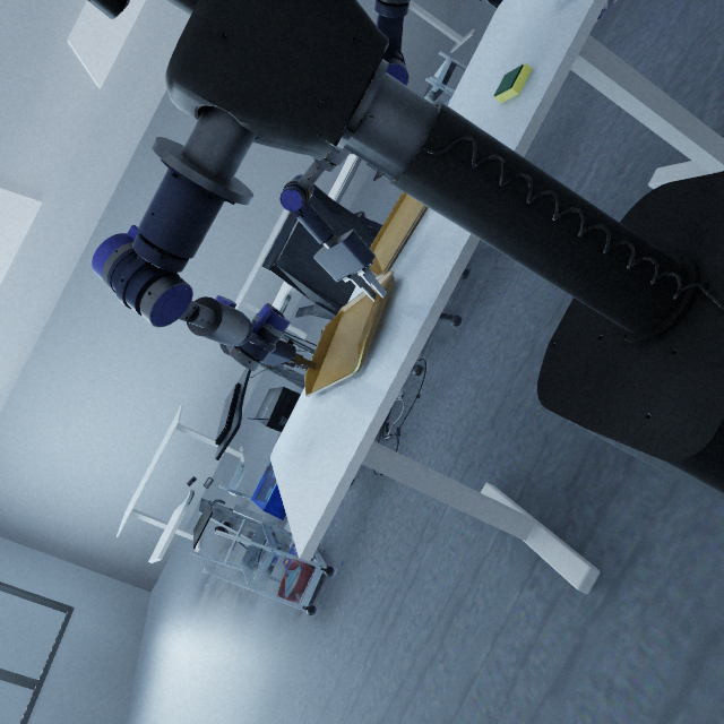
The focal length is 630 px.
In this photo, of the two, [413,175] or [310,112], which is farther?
[413,175]

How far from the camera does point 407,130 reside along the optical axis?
101.5 cm

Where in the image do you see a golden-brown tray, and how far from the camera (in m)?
[342, 360], 1.719 m

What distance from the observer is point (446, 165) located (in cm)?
103.2

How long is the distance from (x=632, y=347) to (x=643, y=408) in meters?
0.156

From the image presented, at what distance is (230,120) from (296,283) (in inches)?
81.01

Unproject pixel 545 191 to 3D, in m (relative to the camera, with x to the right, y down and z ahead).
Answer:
(0.303, -0.280, 1.034)

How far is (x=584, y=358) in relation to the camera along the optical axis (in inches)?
54.09

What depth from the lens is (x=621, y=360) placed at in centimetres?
125.8

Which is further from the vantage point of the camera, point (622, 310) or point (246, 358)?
point (246, 358)

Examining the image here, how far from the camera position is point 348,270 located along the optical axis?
152.8 centimetres

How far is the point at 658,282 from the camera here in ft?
3.767

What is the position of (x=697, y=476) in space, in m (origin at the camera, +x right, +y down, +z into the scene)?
(0.558, 0.191, 1.044)

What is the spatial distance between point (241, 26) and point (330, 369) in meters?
1.013

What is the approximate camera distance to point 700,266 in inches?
46.42

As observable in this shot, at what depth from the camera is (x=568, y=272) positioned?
1.135 metres

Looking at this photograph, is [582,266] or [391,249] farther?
[391,249]

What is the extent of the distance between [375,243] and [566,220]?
978 millimetres
